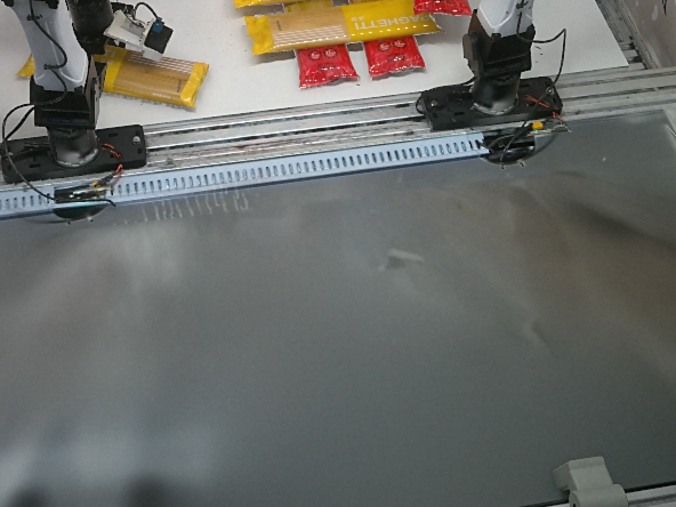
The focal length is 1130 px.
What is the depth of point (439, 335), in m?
1.440
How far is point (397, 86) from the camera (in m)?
1.710
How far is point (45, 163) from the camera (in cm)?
157.5
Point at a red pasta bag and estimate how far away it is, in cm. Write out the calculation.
Pixel: (401, 48)
Endpoints: (366, 59), (420, 50)
Size in the image = √((420 − 366)² + (59 − 50)²) = 55 px
Actual size ≈ 8.4 cm
Distance from the camera = focal length × actual size / size in the image = 1130 × 8.4 / 55 = 172.6 cm
